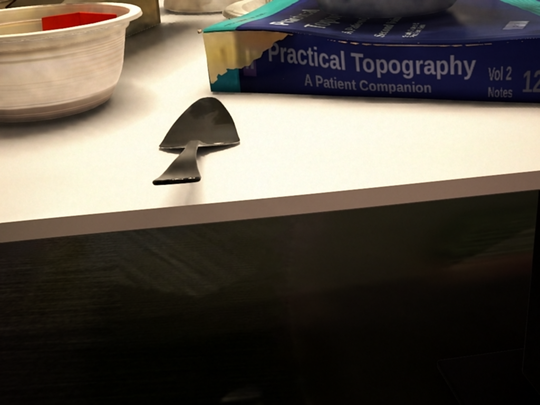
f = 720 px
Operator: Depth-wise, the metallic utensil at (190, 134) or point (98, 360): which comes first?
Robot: The metallic utensil at (190, 134), I think.
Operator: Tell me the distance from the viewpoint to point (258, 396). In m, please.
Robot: Maybe 1.42 m.
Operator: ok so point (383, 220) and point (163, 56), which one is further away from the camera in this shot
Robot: Point (383, 220) is the farther one.
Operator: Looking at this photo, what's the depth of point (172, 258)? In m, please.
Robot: Its depth is about 2.00 m.
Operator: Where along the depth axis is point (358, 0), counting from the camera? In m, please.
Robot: Roughly 0.50 m.
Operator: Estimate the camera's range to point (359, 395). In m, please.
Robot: Close to 1.41 m.
